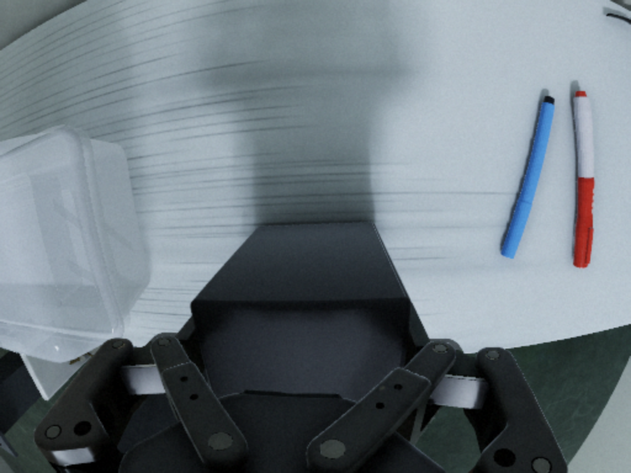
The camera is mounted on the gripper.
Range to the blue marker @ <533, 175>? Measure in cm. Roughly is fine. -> Around 20 centimetres
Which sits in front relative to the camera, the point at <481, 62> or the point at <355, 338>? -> The point at <355, 338>
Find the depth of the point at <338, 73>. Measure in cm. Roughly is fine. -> Around 20 centimetres
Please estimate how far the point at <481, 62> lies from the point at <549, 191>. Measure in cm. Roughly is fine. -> Around 12 centimetres
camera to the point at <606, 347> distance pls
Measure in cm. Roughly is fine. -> Around 77 centimetres
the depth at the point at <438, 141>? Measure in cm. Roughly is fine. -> Around 21 centimetres
